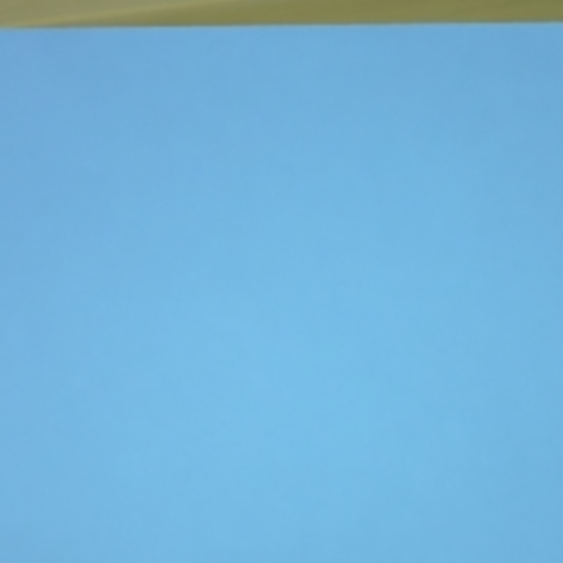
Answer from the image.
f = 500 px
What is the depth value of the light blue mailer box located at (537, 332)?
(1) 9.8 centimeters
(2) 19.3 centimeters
1
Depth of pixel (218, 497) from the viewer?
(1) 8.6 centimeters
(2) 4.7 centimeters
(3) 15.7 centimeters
1
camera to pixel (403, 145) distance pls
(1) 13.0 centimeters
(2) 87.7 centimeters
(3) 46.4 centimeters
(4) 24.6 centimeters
1
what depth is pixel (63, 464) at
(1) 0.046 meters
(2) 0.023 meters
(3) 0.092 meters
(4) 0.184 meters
3
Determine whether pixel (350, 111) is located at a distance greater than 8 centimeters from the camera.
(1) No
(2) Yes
2
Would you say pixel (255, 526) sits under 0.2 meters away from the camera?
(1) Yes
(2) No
1
